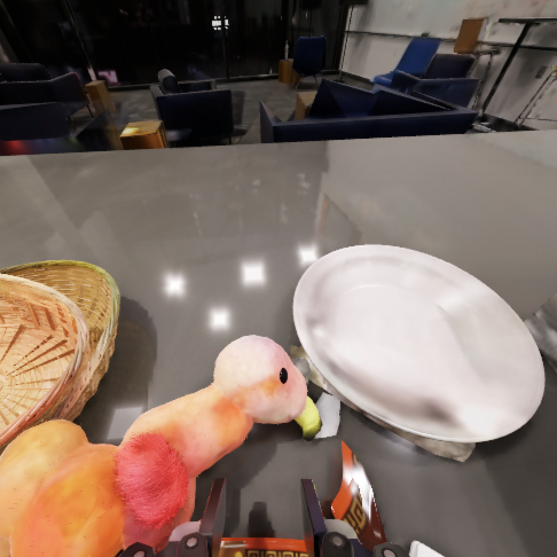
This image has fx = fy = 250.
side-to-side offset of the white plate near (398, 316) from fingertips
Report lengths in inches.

right by 5.8

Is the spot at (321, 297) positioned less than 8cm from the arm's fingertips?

No

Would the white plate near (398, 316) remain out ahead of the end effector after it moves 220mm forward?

No

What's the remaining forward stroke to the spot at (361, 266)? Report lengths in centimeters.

14.0

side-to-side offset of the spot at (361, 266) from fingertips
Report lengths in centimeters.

right by 12.1

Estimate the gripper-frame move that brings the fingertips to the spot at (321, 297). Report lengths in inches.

right by 2.6, up by 4.8, forward by 4.6

